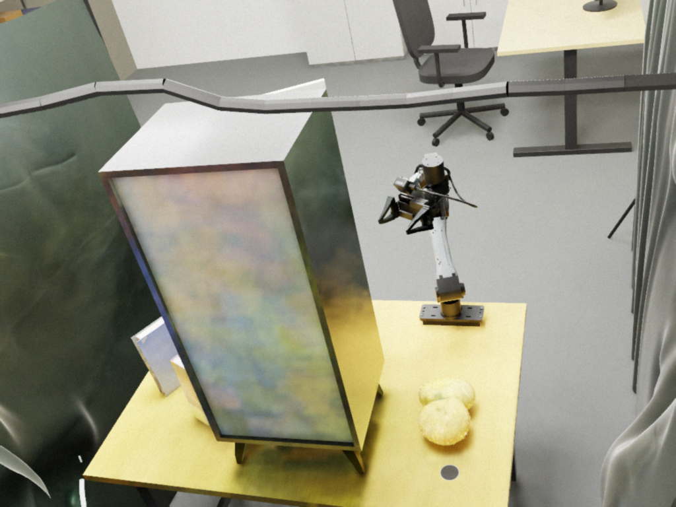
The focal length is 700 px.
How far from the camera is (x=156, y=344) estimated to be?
6.931 ft

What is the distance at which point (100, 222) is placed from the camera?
2.488 meters

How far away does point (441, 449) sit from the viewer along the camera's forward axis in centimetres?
183.6

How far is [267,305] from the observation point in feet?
4.999

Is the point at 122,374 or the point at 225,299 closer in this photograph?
the point at 225,299

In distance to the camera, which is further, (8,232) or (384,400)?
(8,232)

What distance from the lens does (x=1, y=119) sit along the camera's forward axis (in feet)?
7.015

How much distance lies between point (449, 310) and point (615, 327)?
1289 mm

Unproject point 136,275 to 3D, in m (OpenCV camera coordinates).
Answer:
(-0.761, 0.084, 2.655)

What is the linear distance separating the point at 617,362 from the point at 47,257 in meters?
2.267

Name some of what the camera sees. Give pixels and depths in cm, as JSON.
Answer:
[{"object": "cream plush toy", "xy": [455, 404], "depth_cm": 182.8}, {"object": "cabinet", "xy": [269, 315], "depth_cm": 154.1}]

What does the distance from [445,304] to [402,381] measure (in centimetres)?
28.4

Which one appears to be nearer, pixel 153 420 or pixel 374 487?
pixel 374 487

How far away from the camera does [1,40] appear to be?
6.885ft

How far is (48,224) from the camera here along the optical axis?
2.335 m

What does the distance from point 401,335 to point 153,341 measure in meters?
0.762

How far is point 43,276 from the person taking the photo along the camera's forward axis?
92.05 inches

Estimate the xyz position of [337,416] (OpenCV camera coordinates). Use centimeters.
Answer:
(-0.1, 39.3, 169.5)
